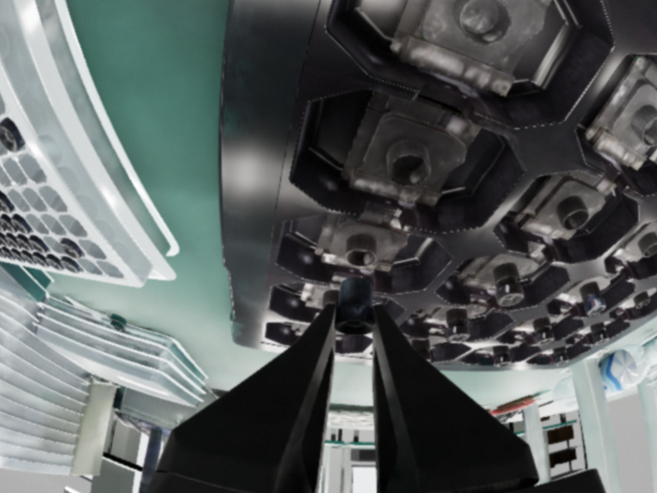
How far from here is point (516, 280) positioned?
5.75 inches

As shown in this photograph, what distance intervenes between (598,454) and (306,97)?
1.660ft

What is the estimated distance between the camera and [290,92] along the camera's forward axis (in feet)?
0.27

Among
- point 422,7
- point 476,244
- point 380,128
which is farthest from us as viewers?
point 476,244

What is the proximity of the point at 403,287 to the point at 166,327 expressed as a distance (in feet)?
0.88

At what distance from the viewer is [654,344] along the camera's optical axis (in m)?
0.25

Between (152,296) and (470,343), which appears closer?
(470,343)

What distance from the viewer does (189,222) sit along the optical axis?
0.17m

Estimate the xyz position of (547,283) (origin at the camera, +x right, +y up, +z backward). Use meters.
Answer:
(0.128, -0.024, -0.161)

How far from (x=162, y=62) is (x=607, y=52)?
14.3cm

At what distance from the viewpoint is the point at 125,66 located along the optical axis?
94 mm

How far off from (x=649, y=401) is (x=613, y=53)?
0.59 metres

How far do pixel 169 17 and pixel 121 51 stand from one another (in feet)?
0.09

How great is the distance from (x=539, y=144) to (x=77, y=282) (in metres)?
0.37

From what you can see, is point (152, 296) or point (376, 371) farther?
point (152, 296)

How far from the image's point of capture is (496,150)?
10.6 cm

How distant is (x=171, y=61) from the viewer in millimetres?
93

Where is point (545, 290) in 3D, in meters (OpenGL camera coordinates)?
(0.127, -0.028, -0.162)

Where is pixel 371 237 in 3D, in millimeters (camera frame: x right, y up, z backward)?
(19, 4, -141)

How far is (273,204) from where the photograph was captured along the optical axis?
11.7cm

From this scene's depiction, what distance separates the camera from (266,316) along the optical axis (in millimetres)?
199

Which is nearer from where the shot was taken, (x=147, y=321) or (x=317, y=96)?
(x=317, y=96)

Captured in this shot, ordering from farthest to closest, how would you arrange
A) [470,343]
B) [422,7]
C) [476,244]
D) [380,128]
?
[470,343] > [476,244] > [380,128] > [422,7]
